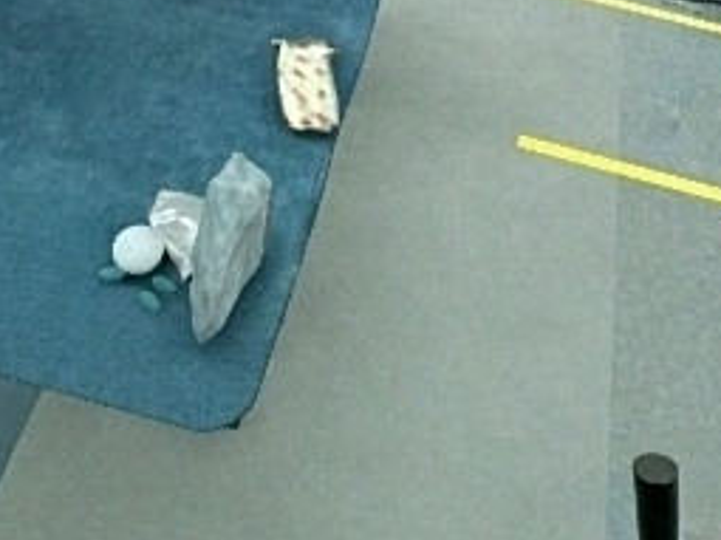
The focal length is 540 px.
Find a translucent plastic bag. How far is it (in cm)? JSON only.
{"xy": [238, 216], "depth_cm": 52.8}
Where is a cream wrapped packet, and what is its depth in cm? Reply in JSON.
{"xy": [306, 72], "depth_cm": 76.1}
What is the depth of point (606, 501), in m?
1.29
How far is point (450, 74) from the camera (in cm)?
181.4
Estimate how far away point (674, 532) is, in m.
0.47
